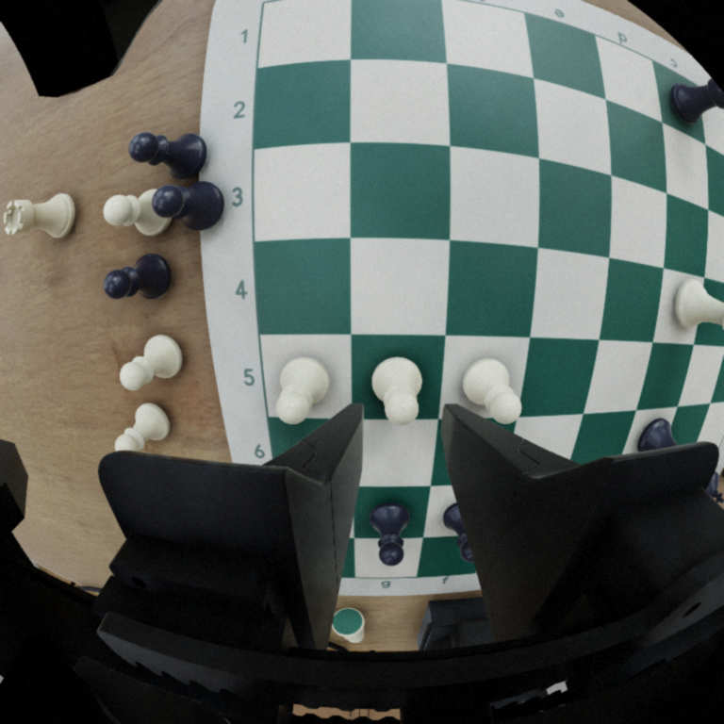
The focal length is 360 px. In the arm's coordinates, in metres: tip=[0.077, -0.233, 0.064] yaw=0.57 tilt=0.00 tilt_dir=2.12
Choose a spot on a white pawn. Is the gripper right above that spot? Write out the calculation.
White pawn: at (401, 378)
Spot straight below the gripper: (401, 413)
Offset right in the image ≈ 0.001 m
Offset up in the image ≈ 0.004 m
Image right, in the arm's axes = (cos(yaw), sin(yaw)) = (cos(0.57), sin(0.57)) = (0.842, 0.540)
Image up, in the arm's axes = (-sin(yaw), cos(yaw)) = (-0.540, 0.842)
Move = offset right × image right + offset up × image up = 0.001 × (0.842, 0.540) + 0.004 × (-0.540, 0.842) = (-0.001, 0.004) m
Goal = tip + move = (0.077, -0.233) + (-0.001, 0.004) = (0.076, -0.229) m
Distance to move = √((-0.001)² + 0.004²) = 0.004 m
Lined up (within 0.02 m)? 0.004 < 0.02, so yes
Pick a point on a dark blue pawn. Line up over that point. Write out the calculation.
Dark blue pawn: at (392, 516)
Spot straight below the gripper: (401, 413)
Offset right in the image ≈ 0.002 m
Offset up in the image ≈ -0.071 m
Image right, in the arm's axes = (cos(yaw), sin(yaw)) = (cos(0.57), sin(0.57)) = (0.842, 0.540)
Image up, in the arm's axes = (-sin(yaw), cos(yaw)) = (-0.540, 0.842)
Move = offset right × image right + offset up × image up = 0.002 × (0.842, 0.540) + (-0.071) × (-0.540, 0.842) = (0.040, -0.059) m
Goal = tip + move = (0.077, -0.233) + (0.040, -0.059) = (0.117, -0.292) m
Distance to move = √(0.040² + (-0.059)²) = 0.071 m
Lined up before the move (within 0.02 m)? 0.071 ≥ 0.02, so no
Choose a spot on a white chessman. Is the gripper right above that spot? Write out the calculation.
White chessman: at (36, 218)
Spot straight below the gripper: (401, 413)
Offset right in the image ≈ -0.162 m
Offset up in the image ≈ 0.081 m
Image right, in the arm's axes = (cos(yaw), sin(yaw)) = (cos(0.57), sin(0.57)) = (0.842, 0.540)
Image up, in the arm's axes = (-sin(yaw), cos(yaw)) = (-0.540, 0.842)
Move = offset right × image right + offset up × image up = -0.162 × (0.842, 0.540) + 0.081 × (-0.540, 0.842) = (-0.180, -0.019) m
Goal = tip + move = (0.077, -0.233) + (-0.180, -0.019) = (-0.103, -0.252) m
Distance to move = √((-0.180)² + (-0.019)²) = 0.181 m
Lined up (within 0.02 m)? 0.181 ≥ 0.02, so no
